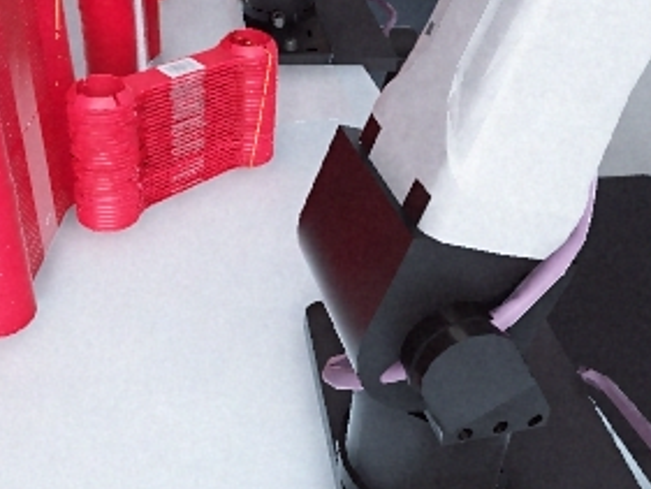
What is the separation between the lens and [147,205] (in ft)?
1.66

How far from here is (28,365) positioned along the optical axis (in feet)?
1.31

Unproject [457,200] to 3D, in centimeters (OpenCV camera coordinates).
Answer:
(3.7, -1.3, 23.5)

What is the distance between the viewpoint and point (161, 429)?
37.9 centimetres

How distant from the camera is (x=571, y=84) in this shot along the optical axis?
228 millimetres

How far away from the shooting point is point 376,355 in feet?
0.86

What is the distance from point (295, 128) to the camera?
601 mm

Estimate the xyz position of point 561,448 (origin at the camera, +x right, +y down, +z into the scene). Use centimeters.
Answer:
(10.3, 8.7, 38.5)

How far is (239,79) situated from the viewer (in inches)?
20.19

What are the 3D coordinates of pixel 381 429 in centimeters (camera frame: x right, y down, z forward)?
(2.0, 6.6, 31.8)

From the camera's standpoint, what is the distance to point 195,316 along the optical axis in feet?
1.43

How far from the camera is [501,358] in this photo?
25.8cm
